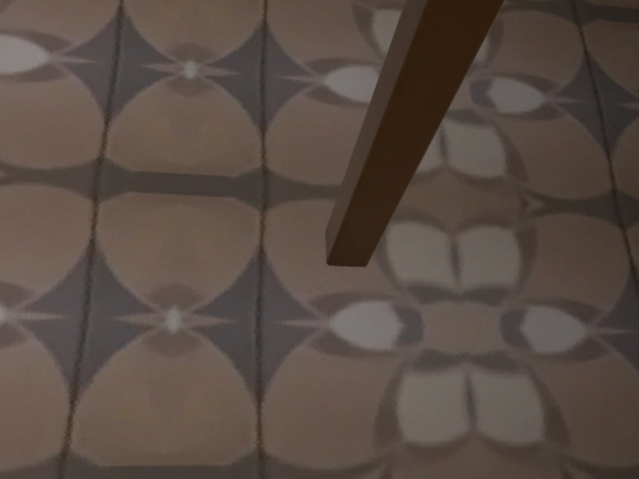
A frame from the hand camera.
The depth at the spot at (x=381, y=221) is 74.1cm.
The photo places the spot at (x=361, y=170) at a depth of 65.7cm.
The estimated depth of the spot at (x=433, y=124) from the camera is 58.3cm.
